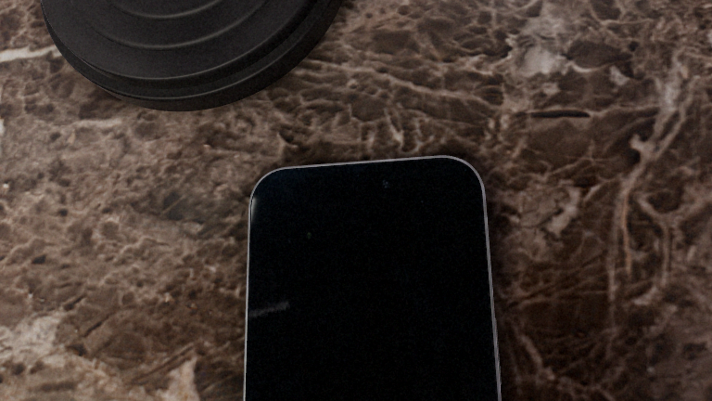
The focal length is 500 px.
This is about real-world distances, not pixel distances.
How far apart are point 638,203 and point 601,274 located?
0.024m

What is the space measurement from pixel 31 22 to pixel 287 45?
10.9 centimetres

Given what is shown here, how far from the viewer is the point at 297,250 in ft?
0.488

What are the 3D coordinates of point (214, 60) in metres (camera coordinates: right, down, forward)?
(-0.045, -0.044, 0.159)

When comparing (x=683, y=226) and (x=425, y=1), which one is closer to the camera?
(x=683, y=226)

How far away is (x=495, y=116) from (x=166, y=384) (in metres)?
0.132

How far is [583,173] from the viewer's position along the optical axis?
15.3 centimetres

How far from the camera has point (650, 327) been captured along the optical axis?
0.460ft

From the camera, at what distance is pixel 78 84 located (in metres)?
0.185

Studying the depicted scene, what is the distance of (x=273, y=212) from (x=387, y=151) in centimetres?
4.1

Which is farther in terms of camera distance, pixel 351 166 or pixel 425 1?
pixel 425 1

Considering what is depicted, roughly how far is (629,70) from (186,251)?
15.2cm

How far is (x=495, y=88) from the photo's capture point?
0.533 feet

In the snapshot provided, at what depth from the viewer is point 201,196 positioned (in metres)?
0.168

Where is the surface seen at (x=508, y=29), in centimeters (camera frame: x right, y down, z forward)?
(5.0, -5.7, 16.7)

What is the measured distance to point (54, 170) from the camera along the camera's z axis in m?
0.178

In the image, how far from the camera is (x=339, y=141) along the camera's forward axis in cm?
16.6

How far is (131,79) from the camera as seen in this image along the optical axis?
163 mm

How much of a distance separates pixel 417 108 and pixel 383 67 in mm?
19

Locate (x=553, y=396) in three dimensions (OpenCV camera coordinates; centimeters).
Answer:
(5.5, 5.4, 14.0)
